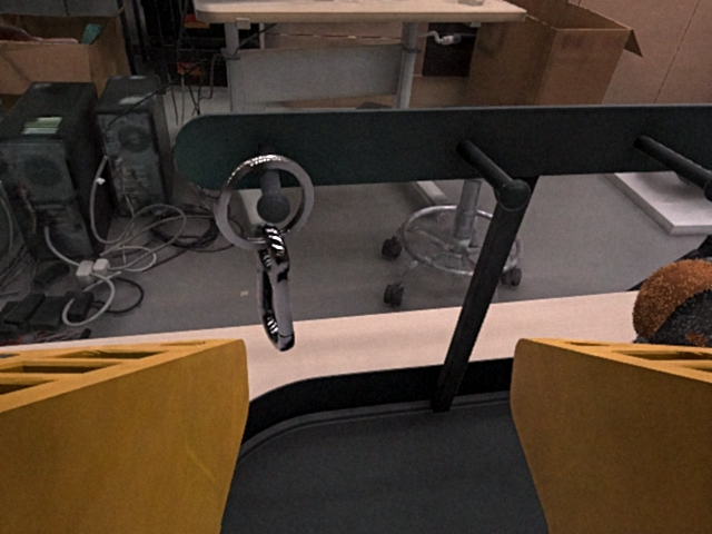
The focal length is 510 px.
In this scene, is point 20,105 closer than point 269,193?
No

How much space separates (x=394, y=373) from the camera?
0.936 feet

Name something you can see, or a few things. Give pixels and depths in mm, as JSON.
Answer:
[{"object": "metal key ring", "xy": [235, 237], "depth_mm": 145}, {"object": "stool", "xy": [467, 208], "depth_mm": 1261}]

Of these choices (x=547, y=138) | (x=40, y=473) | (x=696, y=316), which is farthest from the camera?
(x=696, y=316)

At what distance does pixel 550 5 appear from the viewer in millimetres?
1713

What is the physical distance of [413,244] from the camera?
1.56 m

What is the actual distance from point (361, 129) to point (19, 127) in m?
1.36

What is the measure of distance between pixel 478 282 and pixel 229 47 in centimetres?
144.5

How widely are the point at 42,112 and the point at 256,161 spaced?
1437 millimetres

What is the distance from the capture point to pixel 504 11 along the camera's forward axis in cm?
129.0

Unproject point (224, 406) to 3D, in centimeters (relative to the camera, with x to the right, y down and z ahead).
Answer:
(-2.0, 2.1, 7.7)

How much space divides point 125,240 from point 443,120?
1.38m

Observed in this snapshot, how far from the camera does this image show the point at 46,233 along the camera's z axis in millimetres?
1277

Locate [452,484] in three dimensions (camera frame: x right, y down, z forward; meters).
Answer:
(0.050, 0.114, 0.265)

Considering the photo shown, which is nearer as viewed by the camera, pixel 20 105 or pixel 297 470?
pixel 297 470

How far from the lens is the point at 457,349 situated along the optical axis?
259mm

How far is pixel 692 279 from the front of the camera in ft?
0.66

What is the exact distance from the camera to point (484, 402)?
309 millimetres
